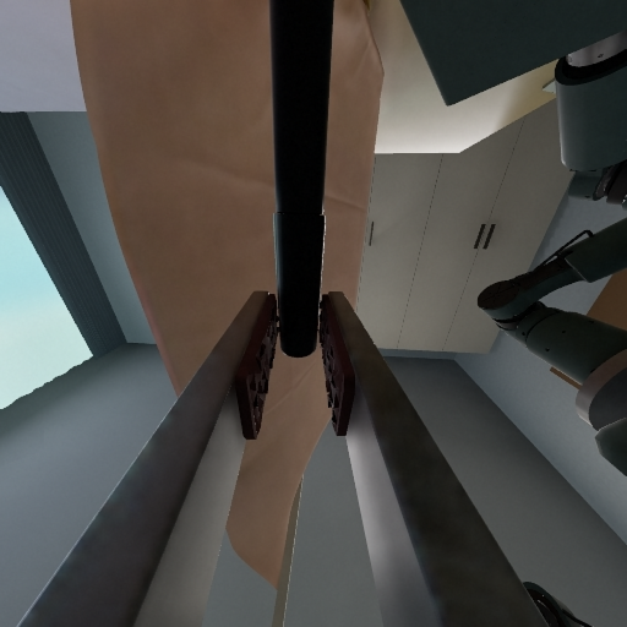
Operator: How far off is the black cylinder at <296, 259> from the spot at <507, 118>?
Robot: Somewhere around 71.9 cm.
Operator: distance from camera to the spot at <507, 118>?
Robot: I'd say 44.2 cm.
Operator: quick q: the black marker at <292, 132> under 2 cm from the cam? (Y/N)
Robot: N
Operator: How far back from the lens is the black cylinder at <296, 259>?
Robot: It's 5.5 cm away.
